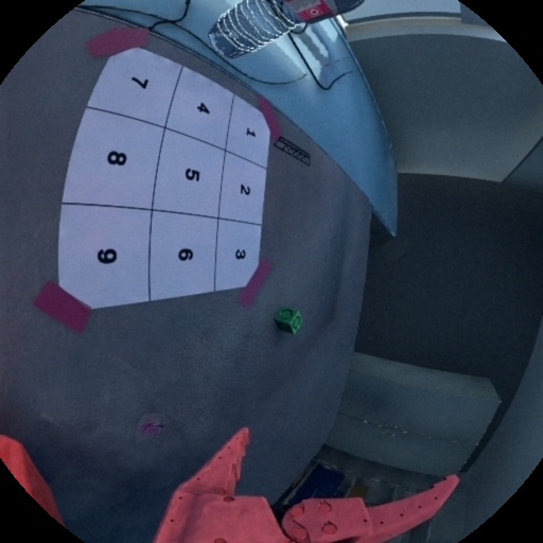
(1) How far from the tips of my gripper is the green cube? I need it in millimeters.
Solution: The gap is 140 mm.
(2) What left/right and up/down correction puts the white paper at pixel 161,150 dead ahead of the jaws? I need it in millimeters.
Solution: It needs 73 mm to the left and 186 mm up.
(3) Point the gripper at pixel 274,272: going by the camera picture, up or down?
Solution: Up, in the camera frame.
